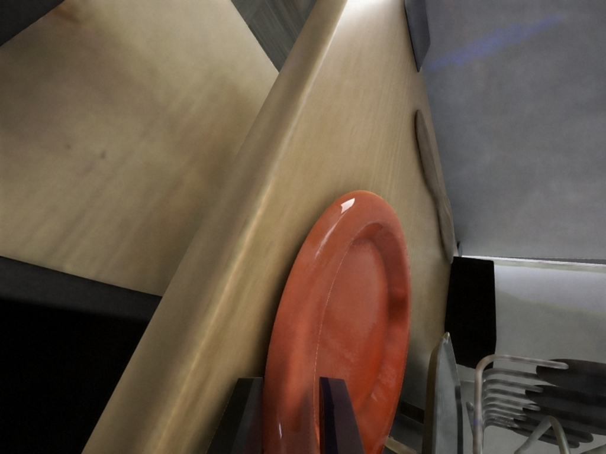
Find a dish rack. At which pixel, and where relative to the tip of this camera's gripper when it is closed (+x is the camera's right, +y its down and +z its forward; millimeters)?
(585, 403), offset (196, 69, 95)

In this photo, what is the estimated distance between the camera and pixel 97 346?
0.63m

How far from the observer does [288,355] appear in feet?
0.20

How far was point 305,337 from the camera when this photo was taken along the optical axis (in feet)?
0.22

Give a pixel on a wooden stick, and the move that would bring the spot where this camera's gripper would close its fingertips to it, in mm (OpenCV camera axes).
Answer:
(447, 223), offset (224, -57, 293)

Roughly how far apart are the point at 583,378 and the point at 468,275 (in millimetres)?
335

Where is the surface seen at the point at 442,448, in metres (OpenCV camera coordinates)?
(0.123, 0.194, 0.203)

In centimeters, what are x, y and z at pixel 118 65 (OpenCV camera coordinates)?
(-16.5, -14.5, 20.7)

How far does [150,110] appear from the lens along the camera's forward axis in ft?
0.75

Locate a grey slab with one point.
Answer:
[441,385]

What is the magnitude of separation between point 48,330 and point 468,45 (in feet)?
3.09

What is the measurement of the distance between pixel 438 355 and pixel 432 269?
162 mm

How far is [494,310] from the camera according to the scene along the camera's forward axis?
37.2 cm

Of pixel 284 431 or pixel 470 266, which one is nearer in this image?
pixel 284 431

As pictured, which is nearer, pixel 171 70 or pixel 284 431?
pixel 284 431

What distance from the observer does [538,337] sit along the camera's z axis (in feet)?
1.79

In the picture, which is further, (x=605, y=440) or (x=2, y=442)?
(x=2, y=442)

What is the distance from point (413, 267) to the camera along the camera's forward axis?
0.22 meters

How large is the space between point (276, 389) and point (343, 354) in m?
0.05

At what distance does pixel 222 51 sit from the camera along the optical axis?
0.950 ft
